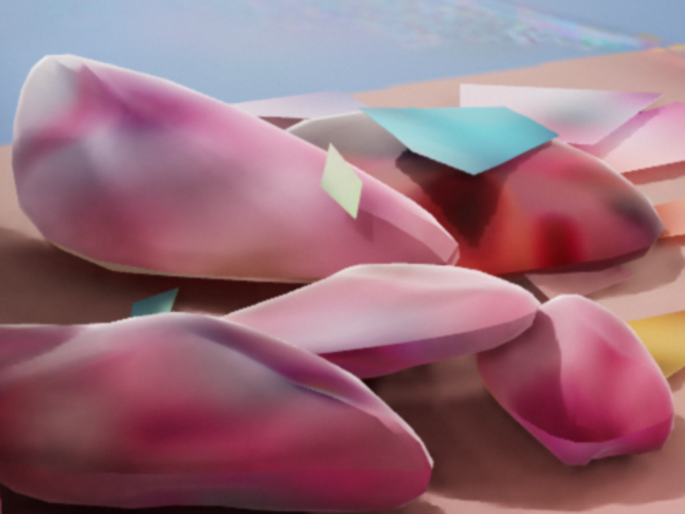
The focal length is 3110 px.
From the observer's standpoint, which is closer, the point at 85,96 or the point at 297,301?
the point at 297,301

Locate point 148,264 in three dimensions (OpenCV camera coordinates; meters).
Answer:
(-0.037, 0.001, 0.590)

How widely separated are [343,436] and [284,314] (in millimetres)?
52

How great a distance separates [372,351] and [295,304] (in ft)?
0.10

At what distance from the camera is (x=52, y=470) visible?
491 mm

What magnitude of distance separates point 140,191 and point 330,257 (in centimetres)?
4.6

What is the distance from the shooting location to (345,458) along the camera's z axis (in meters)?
0.48

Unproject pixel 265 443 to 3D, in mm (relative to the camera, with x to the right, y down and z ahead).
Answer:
(-12, 29, 480)

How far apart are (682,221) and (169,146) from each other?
0.323ft

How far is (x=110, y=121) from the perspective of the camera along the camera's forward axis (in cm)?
59.9

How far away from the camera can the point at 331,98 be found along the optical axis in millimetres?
690

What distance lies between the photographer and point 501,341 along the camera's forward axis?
495 mm

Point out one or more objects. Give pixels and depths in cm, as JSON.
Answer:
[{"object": "pink decoration", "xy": [98, 419], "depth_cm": 49.0}]

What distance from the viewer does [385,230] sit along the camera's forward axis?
556mm

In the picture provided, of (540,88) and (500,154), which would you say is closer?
(500,154)

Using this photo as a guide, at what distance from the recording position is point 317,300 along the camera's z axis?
1.716 feet

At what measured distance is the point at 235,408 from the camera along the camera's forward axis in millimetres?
485
